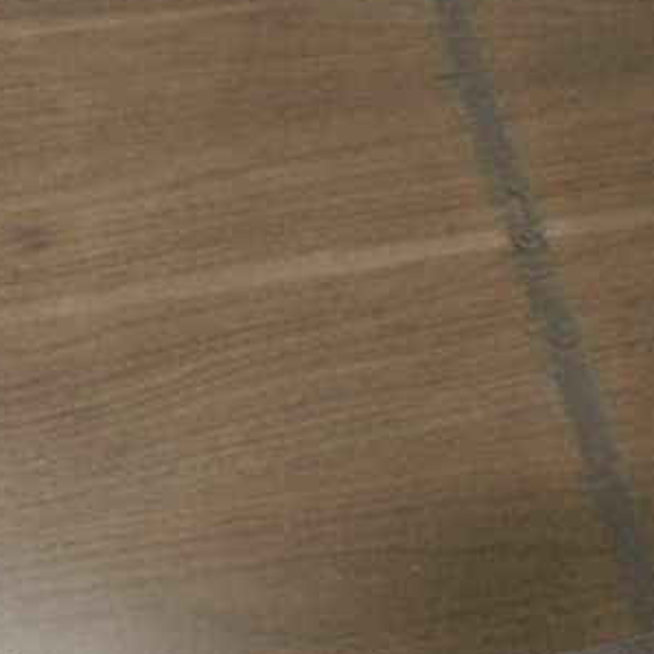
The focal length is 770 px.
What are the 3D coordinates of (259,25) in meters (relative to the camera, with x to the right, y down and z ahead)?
(-0.042, -0.173, 0.479)

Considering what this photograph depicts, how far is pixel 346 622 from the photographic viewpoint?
352mm

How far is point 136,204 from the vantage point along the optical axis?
422mm

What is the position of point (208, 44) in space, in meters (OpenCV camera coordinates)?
(-0.071, -0.160, 0.468)

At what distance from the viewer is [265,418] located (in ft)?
1.26

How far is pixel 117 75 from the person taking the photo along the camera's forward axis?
1.481 feet

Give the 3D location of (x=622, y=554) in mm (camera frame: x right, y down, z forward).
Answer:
(146, 115, 386)

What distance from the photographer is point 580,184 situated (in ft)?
1.53

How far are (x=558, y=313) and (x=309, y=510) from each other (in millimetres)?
174

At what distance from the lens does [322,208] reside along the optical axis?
43.7 centimetres

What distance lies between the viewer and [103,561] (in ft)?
1.13

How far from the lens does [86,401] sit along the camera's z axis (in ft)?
1.23

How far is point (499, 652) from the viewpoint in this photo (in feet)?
1.17

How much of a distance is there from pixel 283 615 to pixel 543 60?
357 millimetres
